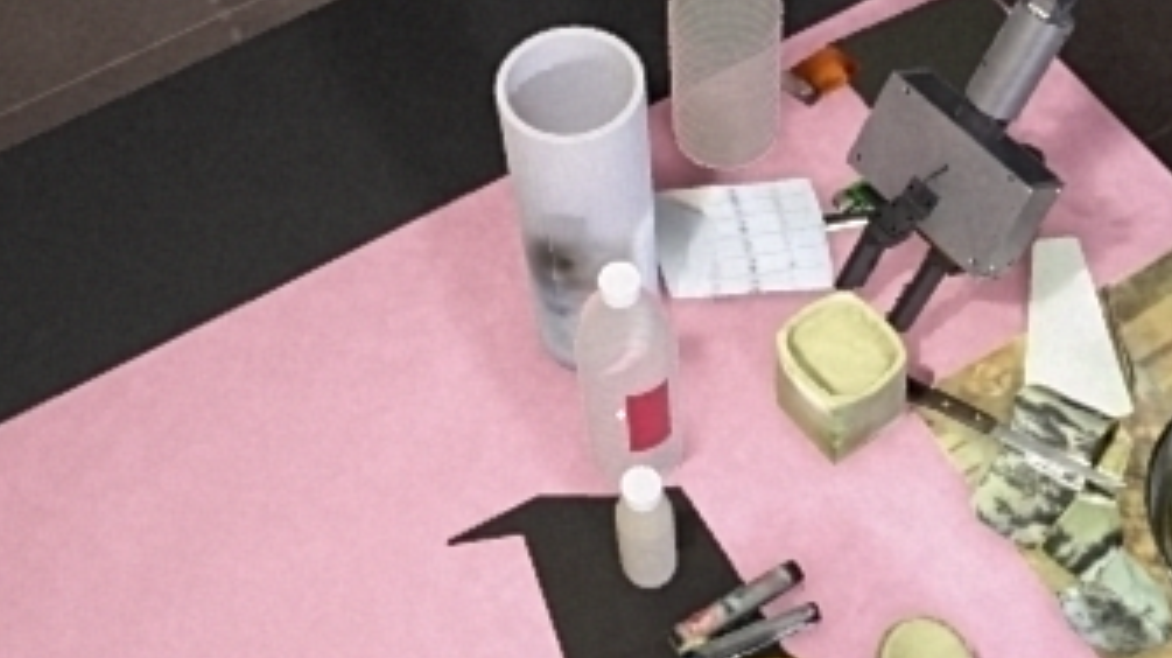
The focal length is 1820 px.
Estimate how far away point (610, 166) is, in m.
1.229
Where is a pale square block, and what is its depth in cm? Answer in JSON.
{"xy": [837, 372], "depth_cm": 133.1}
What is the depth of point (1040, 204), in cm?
128.2
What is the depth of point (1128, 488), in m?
1.346
